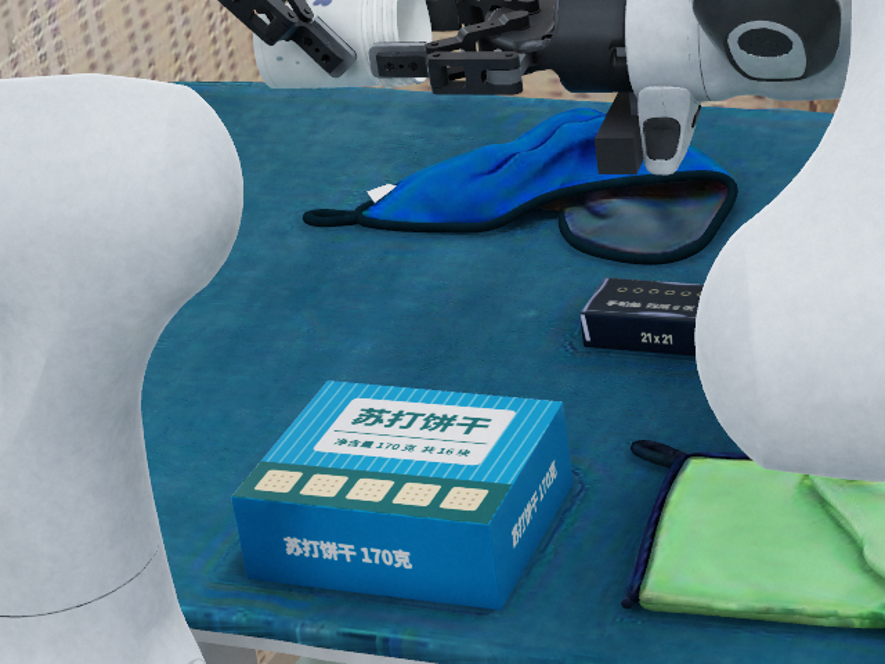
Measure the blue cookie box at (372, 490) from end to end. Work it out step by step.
Actual span ≈ 18.5 cm
Edge pixels: (244, 479), (558, 508)
Span in pixels = sqrt((558 - 244)^2 + (508 - 479)^2) = 315 px
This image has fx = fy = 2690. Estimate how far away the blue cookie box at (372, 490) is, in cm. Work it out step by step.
Depth = focal length * actual span / span in pixels = 2690 * 18.5 / 315 = 158.0 cm
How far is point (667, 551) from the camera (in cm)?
152.3
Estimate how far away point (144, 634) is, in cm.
131.1
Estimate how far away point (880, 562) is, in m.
1.471
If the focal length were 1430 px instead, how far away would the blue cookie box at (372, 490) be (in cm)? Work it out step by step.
Depth = focal length * actual span / span in pixels = 1430 * 18.5 / 315 = 84.0 cm
